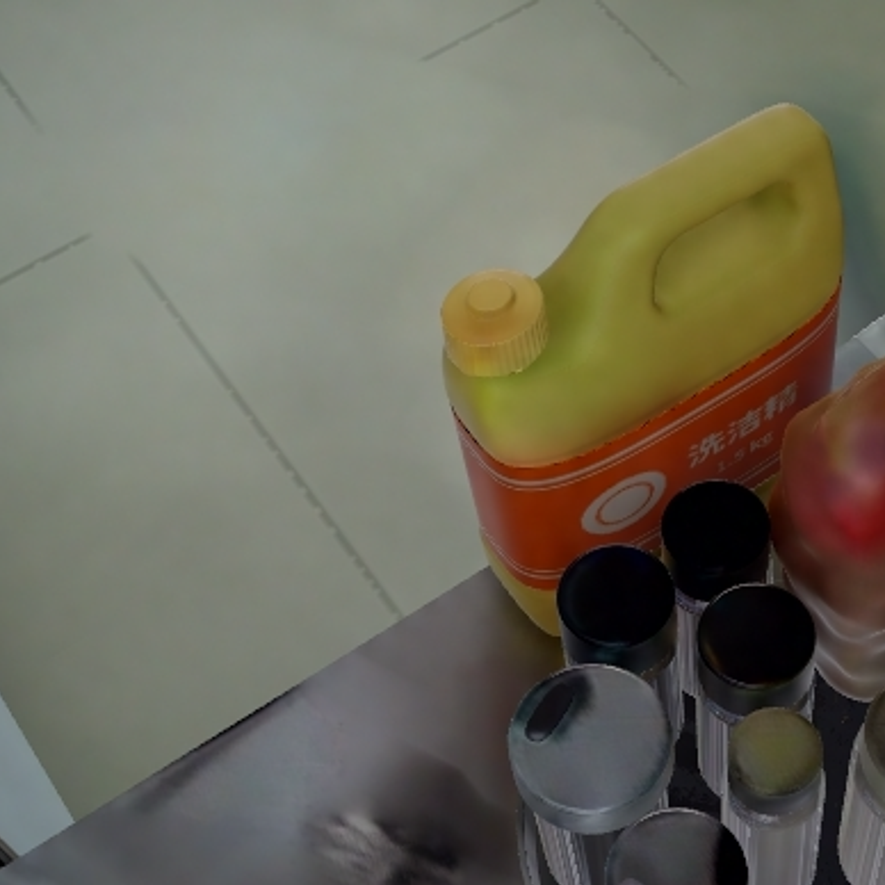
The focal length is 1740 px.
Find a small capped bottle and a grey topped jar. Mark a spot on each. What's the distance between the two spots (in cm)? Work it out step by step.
Small capped bottle: at (776, 788), depth ~ 52.4 cm
Grey topped jar: at (564, 737), depth ~ 54.2 cm
Gap across the image ~ 6.7 cm
Depth gap = 54.2 - 52.4 = 1.8 cm
Distance = sqrt(gap across the image**2 + depth gap**2) = sqrt(6.7**2 + 1.8**2) = 6.9 cm
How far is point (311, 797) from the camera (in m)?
0.65
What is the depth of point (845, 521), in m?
0.54
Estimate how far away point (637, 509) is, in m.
0.62
